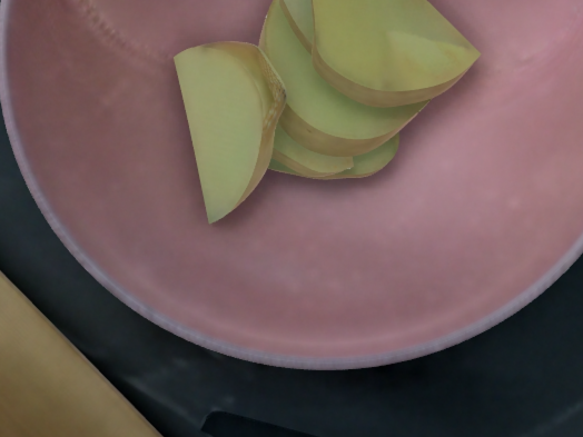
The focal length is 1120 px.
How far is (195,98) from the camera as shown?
0.309m

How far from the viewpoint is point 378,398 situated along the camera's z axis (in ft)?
1.032

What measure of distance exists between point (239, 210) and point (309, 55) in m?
0.047

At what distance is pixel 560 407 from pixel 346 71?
11.1 cm

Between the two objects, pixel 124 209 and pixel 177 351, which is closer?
pixel 124 209

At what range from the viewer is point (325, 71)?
297 millimetres

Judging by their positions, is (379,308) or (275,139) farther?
(275,139)

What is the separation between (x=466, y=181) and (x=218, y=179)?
6.8cm

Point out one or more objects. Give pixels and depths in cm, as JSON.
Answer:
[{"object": "thick potato end slice", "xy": [238, 102], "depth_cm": 29.8}, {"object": "large potato slice", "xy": [353, 29], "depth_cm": 30.1}, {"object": "small potato slice", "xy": [313, 165], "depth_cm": 30.6}]

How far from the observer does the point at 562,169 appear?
283 millimetres

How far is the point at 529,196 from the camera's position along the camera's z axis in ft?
0.953

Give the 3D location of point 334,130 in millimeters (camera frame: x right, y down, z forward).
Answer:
(12, -24, 302)

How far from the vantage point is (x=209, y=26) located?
12.64 inches

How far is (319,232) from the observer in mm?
313

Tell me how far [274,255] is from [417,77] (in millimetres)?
62

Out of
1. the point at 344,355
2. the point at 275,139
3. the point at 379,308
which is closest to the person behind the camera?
the point at 344,355

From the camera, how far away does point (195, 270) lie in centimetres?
29.2

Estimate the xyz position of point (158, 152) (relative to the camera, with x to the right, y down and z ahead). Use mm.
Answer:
(-37, -18, 311)
